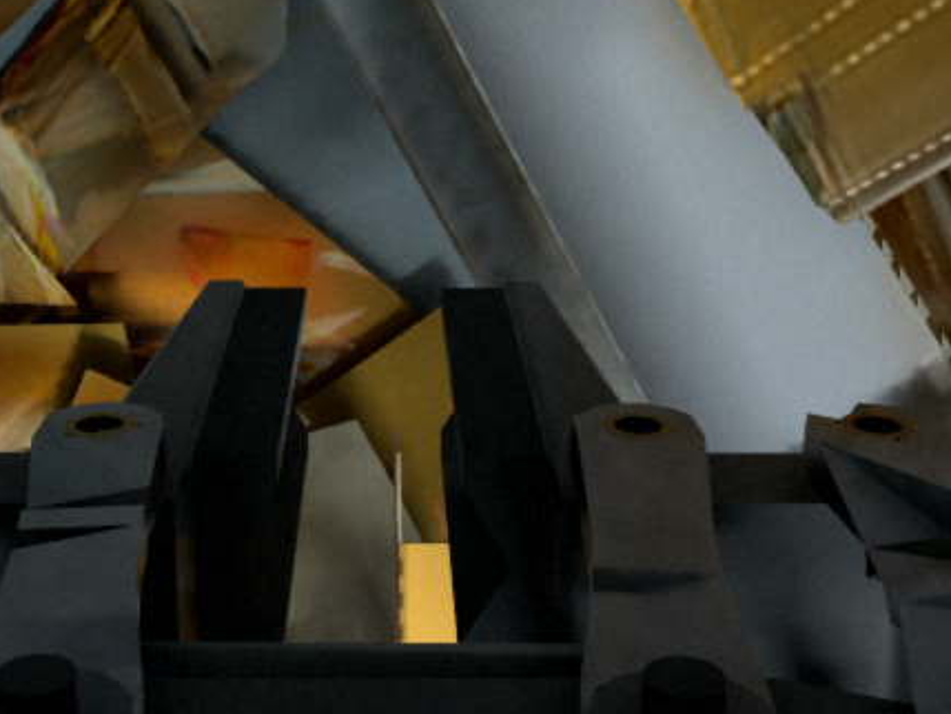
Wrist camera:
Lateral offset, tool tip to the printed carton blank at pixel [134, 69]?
left: 5.1 centimeters
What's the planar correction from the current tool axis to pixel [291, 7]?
left: 1.9 centimeters, up: 2.8 centimeters
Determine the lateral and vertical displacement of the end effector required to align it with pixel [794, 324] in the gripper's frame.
right: 10.5 centimeters, down: 5.5 centimeters
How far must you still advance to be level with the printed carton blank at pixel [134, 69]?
approximately 14.3 centimeters
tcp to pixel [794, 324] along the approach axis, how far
approximately 19.7 centimeters
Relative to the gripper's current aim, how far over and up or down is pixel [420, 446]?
right: 0.9 centimeters, down: 7.4 centimeters
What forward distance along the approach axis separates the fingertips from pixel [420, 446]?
approximately 16.2 centimeters
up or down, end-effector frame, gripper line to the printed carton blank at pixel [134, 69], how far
up: 1.7 centimeters
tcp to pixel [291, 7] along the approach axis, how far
approximately 16.7 centimeters
